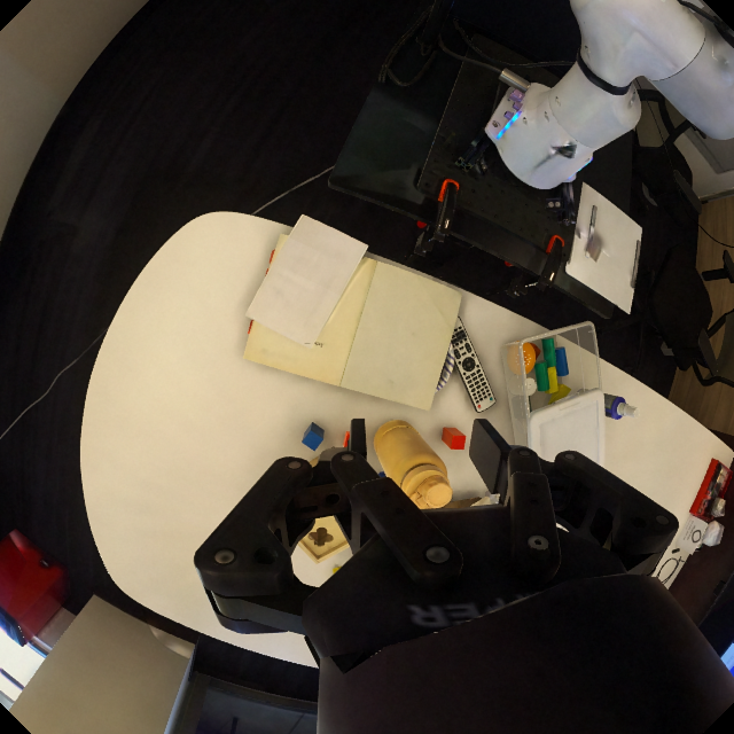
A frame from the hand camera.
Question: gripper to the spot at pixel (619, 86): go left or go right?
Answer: right

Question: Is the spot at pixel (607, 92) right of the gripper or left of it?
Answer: right

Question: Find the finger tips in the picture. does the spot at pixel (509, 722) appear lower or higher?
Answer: lower

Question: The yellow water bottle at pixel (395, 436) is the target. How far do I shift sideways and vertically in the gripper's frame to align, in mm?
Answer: 32 mm right, 195 mm down

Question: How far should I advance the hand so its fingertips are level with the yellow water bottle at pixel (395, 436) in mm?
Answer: roughly 388 mm

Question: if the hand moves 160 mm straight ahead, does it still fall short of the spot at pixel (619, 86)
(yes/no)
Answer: no

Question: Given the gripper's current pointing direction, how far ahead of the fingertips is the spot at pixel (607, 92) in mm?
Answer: roughly 136 mm

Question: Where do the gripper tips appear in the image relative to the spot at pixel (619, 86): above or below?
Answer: below

